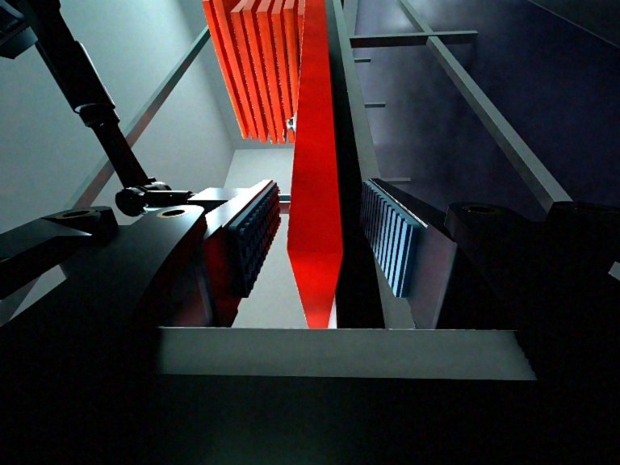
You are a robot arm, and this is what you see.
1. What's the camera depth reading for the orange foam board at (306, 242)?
Around 8.5 cm.
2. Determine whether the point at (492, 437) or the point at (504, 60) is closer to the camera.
The point at (492, 437).
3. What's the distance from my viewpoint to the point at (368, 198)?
Around 9.6 cm.
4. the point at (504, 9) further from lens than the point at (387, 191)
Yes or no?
Yes.
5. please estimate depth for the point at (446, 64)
Around 91.6 cm.
